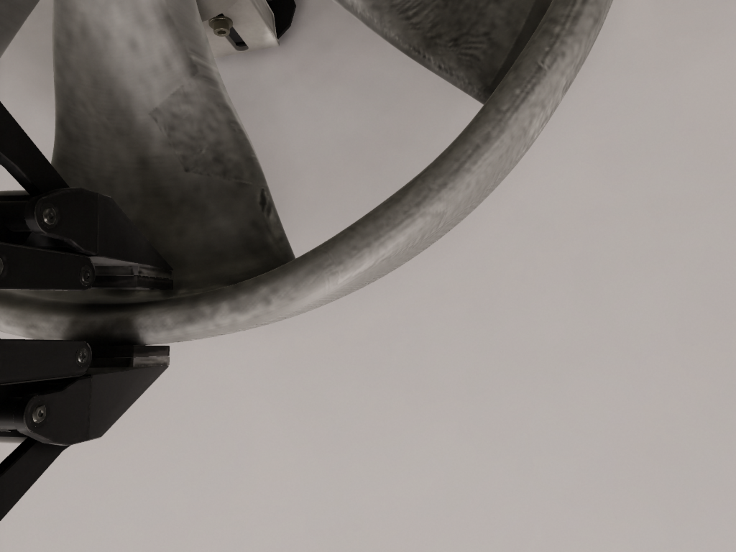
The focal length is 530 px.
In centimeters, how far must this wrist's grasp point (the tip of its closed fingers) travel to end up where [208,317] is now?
3.5

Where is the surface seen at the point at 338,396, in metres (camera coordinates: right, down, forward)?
(-0.013, 0.055, 0.243)

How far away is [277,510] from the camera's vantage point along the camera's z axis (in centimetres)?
24.6

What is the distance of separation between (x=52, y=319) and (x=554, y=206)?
0.637 feet

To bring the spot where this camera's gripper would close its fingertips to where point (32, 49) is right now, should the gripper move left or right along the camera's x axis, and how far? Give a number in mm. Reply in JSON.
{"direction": "left", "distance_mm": 95}

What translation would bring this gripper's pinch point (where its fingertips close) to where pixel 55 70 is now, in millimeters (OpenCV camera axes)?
(-24, -75, 3)

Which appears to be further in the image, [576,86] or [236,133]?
[576,86]

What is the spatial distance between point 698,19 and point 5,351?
274mm

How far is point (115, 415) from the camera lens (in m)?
0.123

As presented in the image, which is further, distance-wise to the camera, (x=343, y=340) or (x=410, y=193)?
(x=343, y=340)

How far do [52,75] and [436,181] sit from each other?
22.9cm

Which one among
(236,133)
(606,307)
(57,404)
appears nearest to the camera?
(57,404)

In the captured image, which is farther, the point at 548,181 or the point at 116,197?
the point at 548,181

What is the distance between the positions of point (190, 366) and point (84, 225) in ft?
0.504

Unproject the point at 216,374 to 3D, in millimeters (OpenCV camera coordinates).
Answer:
(-71, 46, 250)

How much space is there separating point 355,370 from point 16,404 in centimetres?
15.9

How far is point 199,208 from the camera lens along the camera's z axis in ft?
0.556

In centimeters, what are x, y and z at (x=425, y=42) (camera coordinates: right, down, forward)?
(1.7, -7.1, 16.1)

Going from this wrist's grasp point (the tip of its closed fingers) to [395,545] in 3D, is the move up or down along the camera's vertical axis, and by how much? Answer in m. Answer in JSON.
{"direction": "down", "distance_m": 0.108}

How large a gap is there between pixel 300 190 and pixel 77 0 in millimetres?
117

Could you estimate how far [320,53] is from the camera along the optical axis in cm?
24.7

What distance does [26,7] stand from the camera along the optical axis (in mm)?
175

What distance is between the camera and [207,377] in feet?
0.823

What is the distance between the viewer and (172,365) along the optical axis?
0.830ft

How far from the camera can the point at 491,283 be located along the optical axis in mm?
236

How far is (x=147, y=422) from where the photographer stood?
0.254m

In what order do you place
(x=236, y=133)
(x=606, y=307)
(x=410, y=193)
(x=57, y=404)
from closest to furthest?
1. (x=57, y=404)
2. (x=410, y=193)
3. (x=236, y=133)
4. (x=606, y=307)
